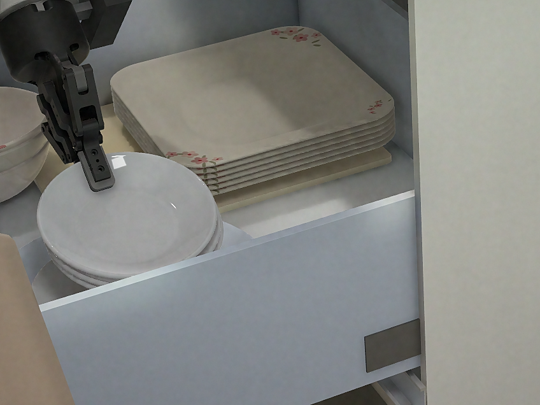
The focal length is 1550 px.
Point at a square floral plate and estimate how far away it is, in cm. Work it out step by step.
Pixel: (289, 69)
Opposite edges: (140, 123), (359, 67)
Size in pixels = √((359 - 140)² + (123 - 67)²) = 226 px
Real size ≈ 23.8 cm
Depth = focal length · real size / size in pixels = 1550 · 23.8 / 226 = 163.2 cm
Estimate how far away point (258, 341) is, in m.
1.211
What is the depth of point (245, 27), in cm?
172.5
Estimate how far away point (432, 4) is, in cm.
112.8
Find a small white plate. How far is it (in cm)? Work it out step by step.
Pixel: (180, 213)
Opposite edges: (42, 238), (208, 187)
Size in pixels = √((208 - 42)² + (238 - 187)²) = 174 px
Real size ≈ 15.1 cm
Depth = focal length · real size / size in pixels = 1550 · 15.1 / 174 = 134.5 cm
